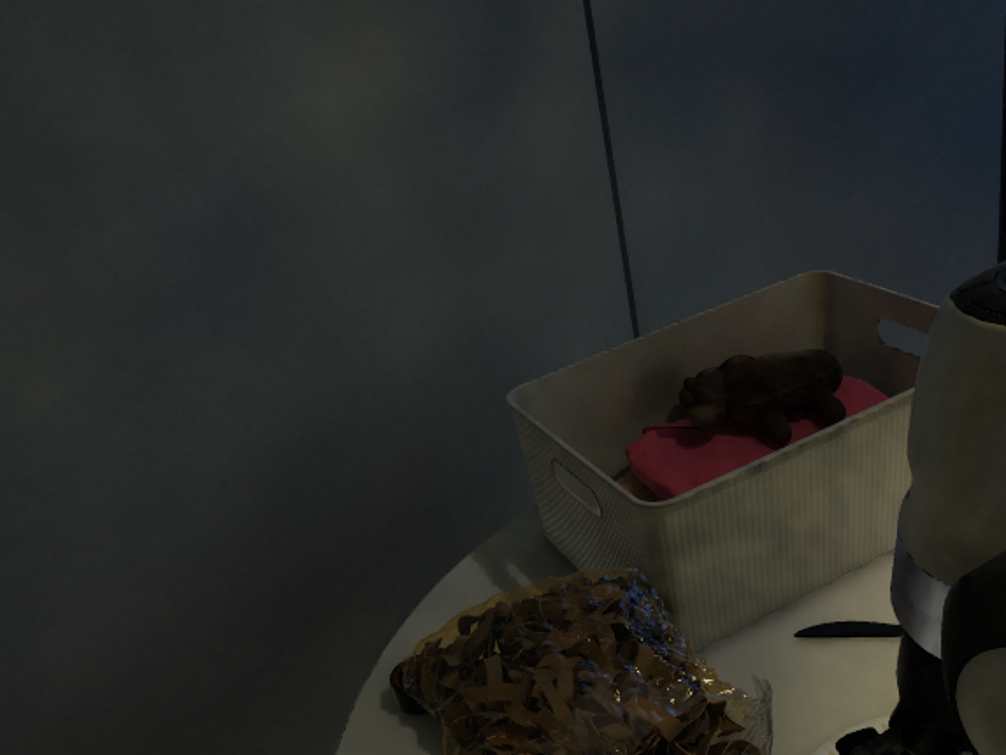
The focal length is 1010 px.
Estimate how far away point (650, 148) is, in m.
1.349
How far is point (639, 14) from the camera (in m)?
1.276
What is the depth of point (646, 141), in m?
1.342
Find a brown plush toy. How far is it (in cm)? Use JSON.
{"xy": [748, 402], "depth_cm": 92.3}
